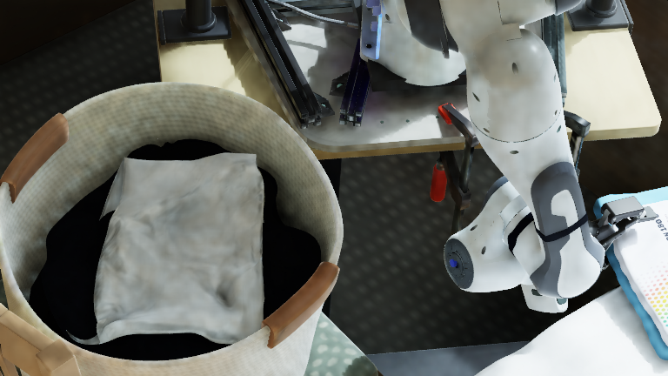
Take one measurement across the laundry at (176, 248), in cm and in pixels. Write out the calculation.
Real size ≈ 19.3 cm
Edges: (101, 248), (262, 248)
Apparent size = 262 - 101 = 161 px
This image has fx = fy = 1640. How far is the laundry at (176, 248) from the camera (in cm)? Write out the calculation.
Depth = focal length * real size / apparent size = 1640 * 19.3 / 161 = 196.6 cm
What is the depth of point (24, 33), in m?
3.425
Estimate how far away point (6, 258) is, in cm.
186.7
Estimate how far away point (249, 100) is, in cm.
203.8
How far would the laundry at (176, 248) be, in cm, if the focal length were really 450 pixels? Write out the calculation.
Depth = focal length * real size / apparent size = 450 * 19.3 / 161 = 53.9 cm
